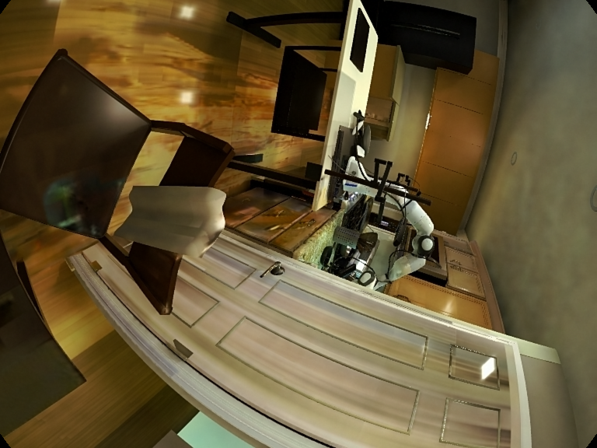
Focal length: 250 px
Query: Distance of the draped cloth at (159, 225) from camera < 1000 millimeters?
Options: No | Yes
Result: Yes
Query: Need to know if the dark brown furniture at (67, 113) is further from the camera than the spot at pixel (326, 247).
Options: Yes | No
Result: No
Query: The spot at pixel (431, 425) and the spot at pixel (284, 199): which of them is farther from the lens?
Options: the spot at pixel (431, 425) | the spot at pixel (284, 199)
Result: the spot at pixel (284, 199)
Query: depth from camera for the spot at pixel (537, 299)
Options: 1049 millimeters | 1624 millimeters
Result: 1049 millimeters
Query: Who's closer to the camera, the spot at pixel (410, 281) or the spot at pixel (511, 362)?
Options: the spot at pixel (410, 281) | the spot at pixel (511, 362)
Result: the spot at pixel (511, 362)
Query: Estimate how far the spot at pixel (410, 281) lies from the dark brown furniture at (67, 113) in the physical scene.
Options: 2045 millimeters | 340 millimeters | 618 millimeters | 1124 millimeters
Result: 2045 millimeters
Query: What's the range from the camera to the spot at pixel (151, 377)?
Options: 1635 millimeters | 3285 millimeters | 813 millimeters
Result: 1635 millimeters
